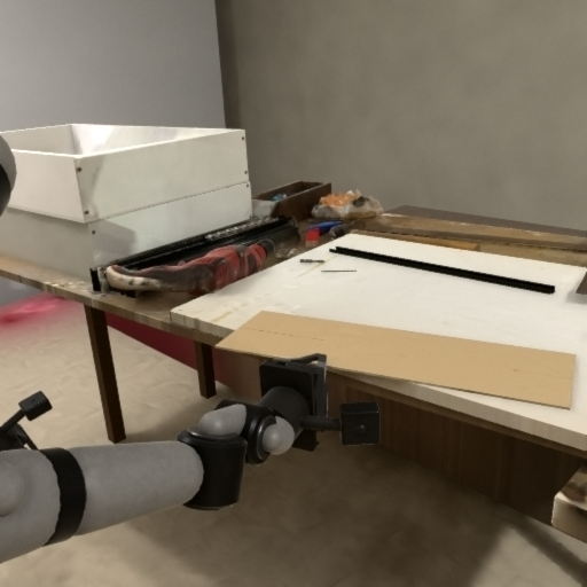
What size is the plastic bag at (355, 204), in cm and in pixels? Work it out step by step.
Physical size ≈ 15.4 cm
Edge pixels: (318, 204), (379, 204)
Size in the image = 379 - 318 = 61 px
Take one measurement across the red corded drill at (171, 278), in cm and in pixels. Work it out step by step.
Physical size ≈ 27.2 cm
Edge pixels: (118, 287), (262, 263)
Size in the image = sqrt((262 - 118)^2 + (287 - 263)^2) = 146 px
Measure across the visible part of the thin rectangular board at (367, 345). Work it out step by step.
Physical size ≈ 45.2 cm
Edge pixels: (242, 324), (573, 382)
Size in the image = sqrt((573 - 242)^2 + (382 - 324)^2) = 336 px
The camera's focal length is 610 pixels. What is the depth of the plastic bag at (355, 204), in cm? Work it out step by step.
Distance from the camera = focal length * physical size / size in the image = 610 * 15.4 / 61 = 154.0 cm
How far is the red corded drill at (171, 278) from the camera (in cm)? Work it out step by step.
Distance from the camera = focal length * physical size / size in the image = 610 * 27.2 / 146 = 113.6 cm
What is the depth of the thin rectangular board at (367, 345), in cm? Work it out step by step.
Distance from the camera = focal length * physical size / size in the image = 610 * 45.2 / 336 = 82.1 cm
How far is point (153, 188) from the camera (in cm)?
126.4
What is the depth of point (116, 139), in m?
1.743
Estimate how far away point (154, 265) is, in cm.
117.0
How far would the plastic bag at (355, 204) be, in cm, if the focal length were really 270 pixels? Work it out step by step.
Distance from the camera = focal length * physical size / size in the image = 270 * 15.4 / 61 = 68.2 cm
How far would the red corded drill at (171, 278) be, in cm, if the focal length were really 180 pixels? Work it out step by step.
Distance from the camera = focal length * physical size / size in the image = 180 * 27.2 / 146 = 33.5 cm
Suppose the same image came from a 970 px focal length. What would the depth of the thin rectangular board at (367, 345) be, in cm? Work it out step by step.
Distance from the camera = focal length * physical size / size in the image = 970 * 45.2 / 336 = 130.5 cm
